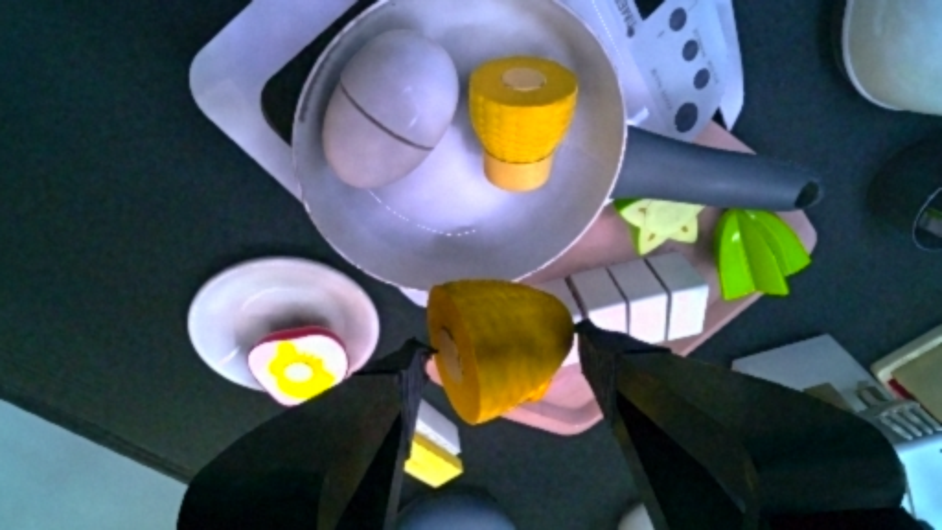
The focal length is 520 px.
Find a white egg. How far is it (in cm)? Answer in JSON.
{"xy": [361, 144], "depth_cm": 16.5}
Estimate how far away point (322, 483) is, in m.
0.07
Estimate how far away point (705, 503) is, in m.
0.11
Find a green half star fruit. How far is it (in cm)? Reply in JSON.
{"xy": [762, 241], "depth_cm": 27.0}
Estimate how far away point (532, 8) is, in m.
0.17
